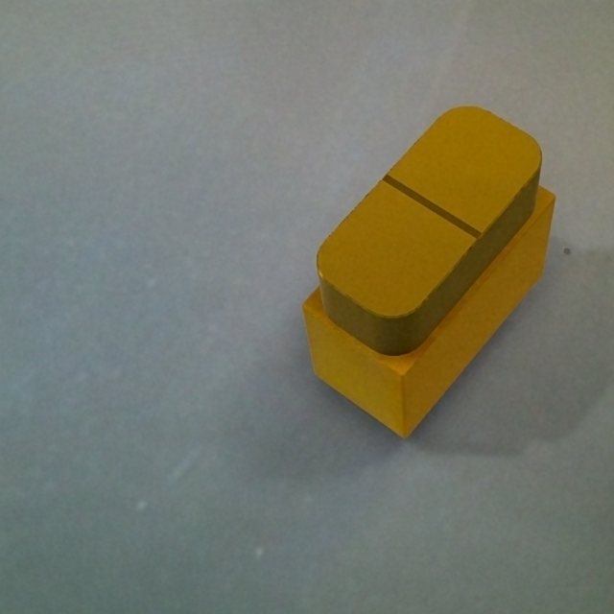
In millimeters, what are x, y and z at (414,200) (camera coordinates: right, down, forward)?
(25, -24, 271)

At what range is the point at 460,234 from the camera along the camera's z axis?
0.266 m

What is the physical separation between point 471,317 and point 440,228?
3.2 cm

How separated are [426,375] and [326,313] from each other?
0.029 m

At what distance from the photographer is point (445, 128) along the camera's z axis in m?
0.280

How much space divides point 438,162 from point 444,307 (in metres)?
0.034

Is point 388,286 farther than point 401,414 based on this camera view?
No

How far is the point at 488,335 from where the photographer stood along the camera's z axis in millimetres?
313

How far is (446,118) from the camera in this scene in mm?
282

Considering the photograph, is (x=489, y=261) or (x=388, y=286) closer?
(x=388, y=286)

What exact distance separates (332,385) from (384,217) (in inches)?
2.35

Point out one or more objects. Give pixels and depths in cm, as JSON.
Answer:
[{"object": "yellow block", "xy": [423, 245], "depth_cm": 26.5}]

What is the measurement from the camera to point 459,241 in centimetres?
26.5

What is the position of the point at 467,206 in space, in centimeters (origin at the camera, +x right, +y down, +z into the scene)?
(3.6, -2.3, 26.9)

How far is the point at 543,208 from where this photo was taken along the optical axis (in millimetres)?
289

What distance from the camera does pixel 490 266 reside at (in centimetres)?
28.3

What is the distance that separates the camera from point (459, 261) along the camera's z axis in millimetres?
263
